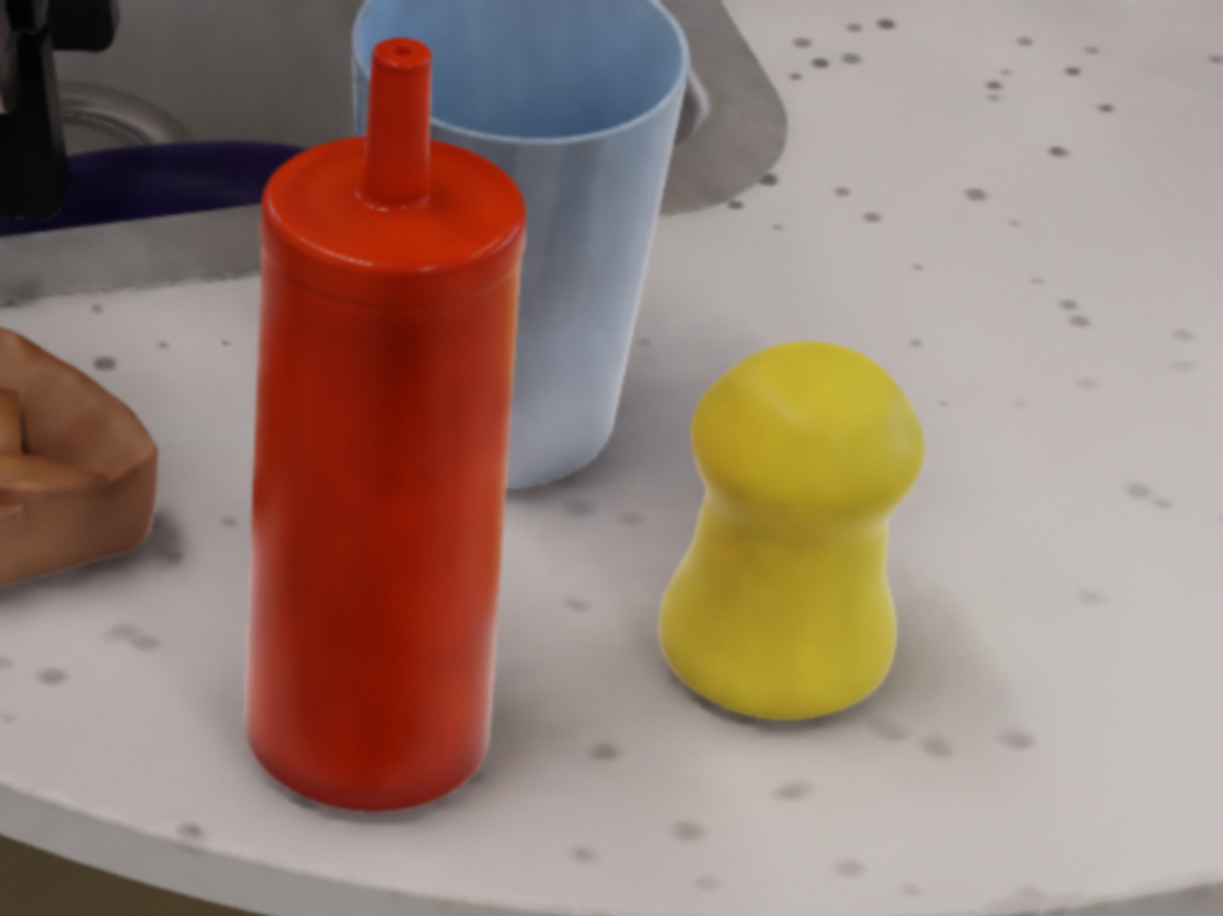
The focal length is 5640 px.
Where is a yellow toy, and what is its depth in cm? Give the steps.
Position in the image: (796, 605)
Edges: (764, 717), (820, 341)
Size in the image = sqrt((820 - 764)**2 + (717 - 341)**2) = 380 px
Actual size ~ 5.4 cm
Distance from the camera = focal length * actual size / size in the image = 5640 * 5.4 / 380 = 80.1 cm
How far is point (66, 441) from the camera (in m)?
0.810
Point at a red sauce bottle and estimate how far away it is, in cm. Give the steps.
Position in the image: (354, 723)
Edges: (255, 421), (509, 429)
Size in the image = sqrt((509 - 255)**2 + (429 - 421)**2) = 254 px
Actual size ~ 3.4 cm
Distance from the camera = focal length * actual size / size in the image = 5640 * 3.4 / 254 = 75.5 cm
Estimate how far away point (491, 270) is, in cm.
73.0
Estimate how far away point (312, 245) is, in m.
0.727
